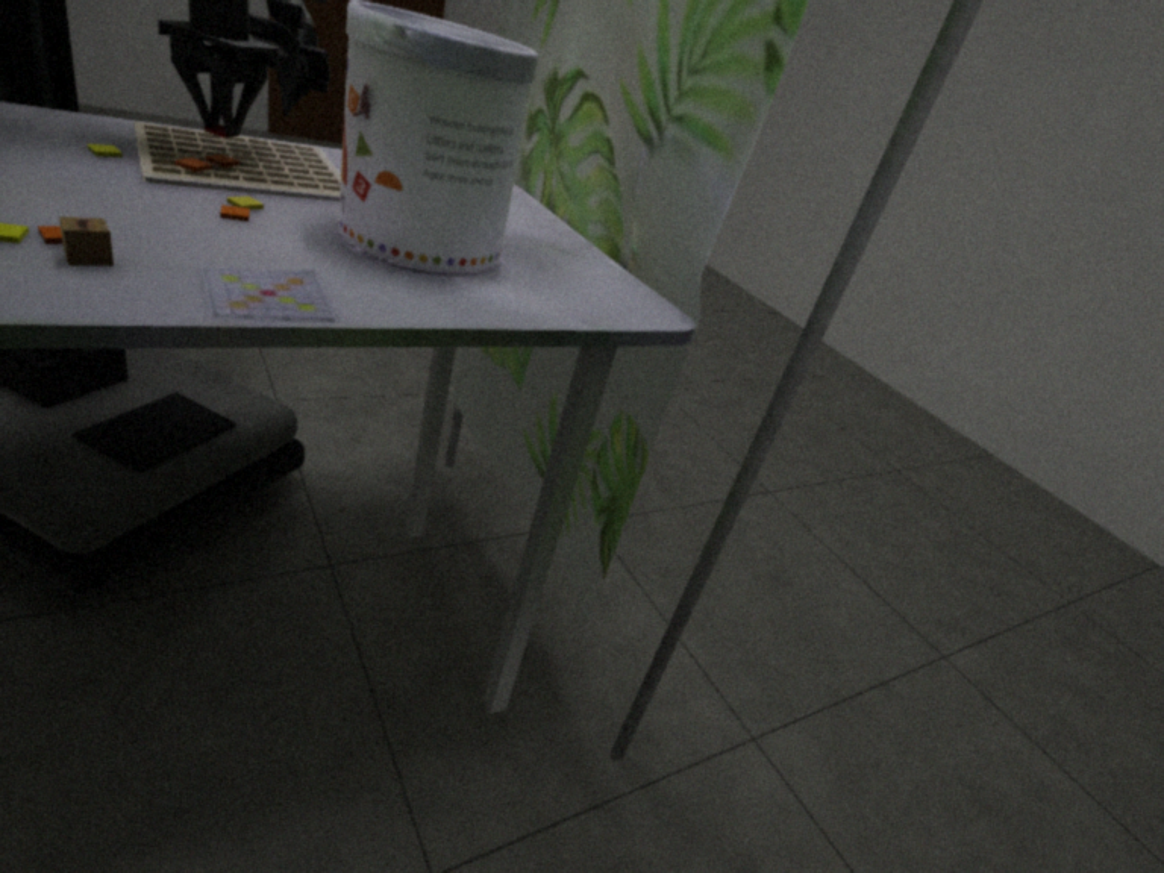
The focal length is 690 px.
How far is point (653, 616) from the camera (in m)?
1.430
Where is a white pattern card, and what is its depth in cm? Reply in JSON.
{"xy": [240, 291], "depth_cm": 56.7}
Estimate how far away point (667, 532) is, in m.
1.680
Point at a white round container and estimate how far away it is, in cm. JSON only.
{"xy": [400, 164], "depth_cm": 64.3}
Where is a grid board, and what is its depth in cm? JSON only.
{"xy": [267, 167], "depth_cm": 85.1}
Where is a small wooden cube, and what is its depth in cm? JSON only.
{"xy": [84, 244], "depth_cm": 53.1}
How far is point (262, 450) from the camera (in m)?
1.317
